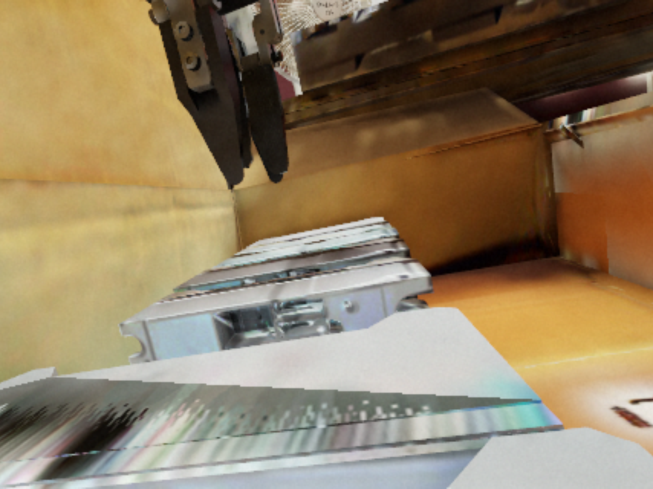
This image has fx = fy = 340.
the spot at x=61, y=156 vs the spot at x=20, y=472 nearer	The spot at x=20, y=472
measured distance the spot at x=537, y=236 to the spot at x=424, y=260	4.2 inches
the spot at x=537, y=236 depth (from camera)	13.6 inches
direct distance the spot at x=20, y=472–the spot at x=580, y=210	14.6 inches
